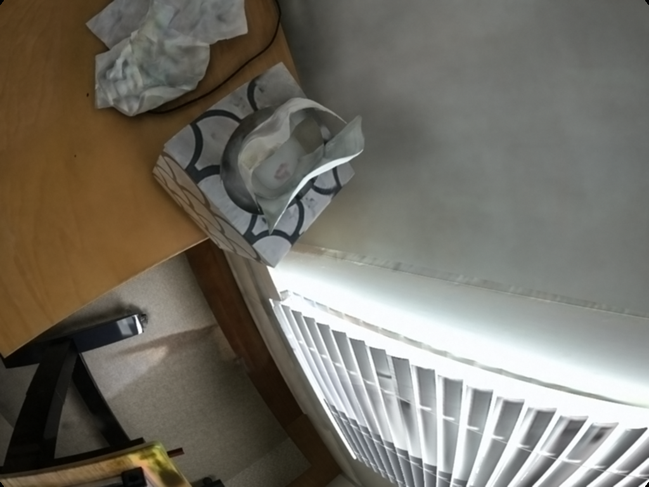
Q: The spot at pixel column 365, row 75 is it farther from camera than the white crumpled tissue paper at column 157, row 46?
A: yes
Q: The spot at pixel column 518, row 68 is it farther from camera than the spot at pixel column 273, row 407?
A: no
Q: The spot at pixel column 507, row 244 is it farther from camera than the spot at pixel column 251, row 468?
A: no
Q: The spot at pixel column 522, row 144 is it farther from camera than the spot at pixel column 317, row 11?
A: no
